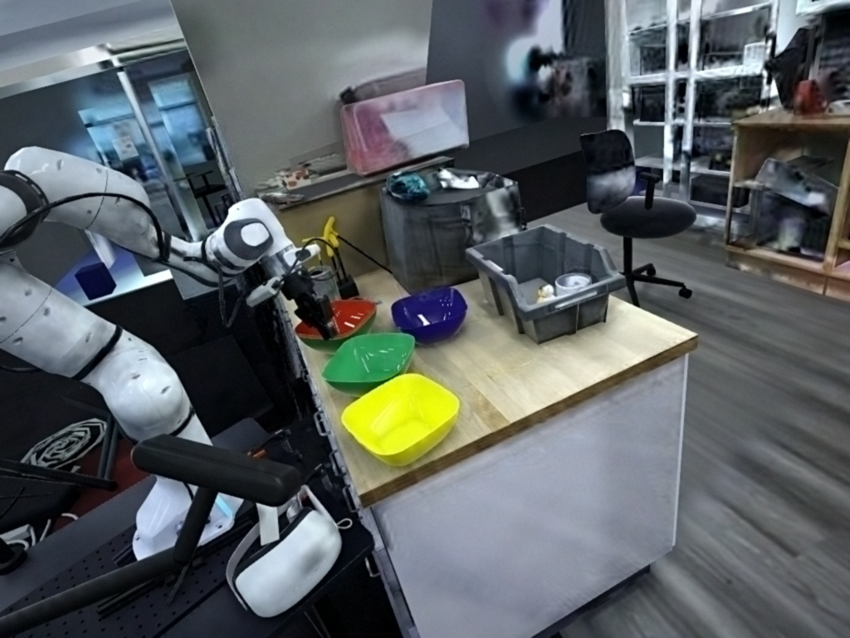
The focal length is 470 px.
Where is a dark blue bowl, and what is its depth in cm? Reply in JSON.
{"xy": [444, 312], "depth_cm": 133.9}
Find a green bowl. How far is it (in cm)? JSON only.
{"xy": [371, 354], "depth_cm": 118.7}
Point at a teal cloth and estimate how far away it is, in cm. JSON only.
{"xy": [407, 185], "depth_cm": 148.1}
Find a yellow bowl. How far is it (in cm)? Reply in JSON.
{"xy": [400, 405], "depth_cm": 99.0}
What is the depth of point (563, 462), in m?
1.07
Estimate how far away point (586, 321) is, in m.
1.15
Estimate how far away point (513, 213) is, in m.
1.45
